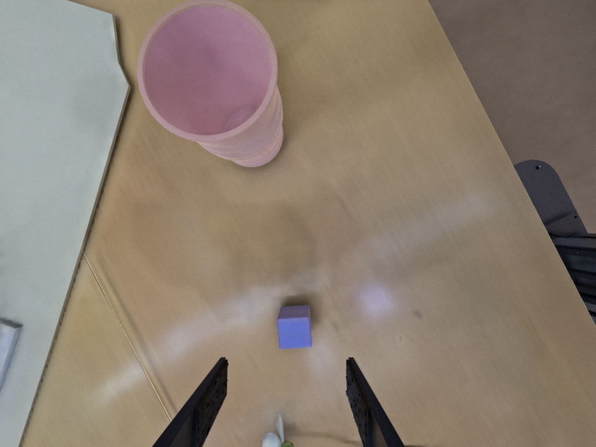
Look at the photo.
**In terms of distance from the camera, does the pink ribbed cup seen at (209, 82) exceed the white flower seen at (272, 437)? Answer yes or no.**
no

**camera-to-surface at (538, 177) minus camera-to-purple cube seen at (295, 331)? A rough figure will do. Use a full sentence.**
The surface at (538, 177) sits deeper in the scene than the purple cube seen at (295, 331), by 38 centimeters.

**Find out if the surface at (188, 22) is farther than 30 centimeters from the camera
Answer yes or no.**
no

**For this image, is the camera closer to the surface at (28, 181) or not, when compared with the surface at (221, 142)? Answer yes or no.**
no

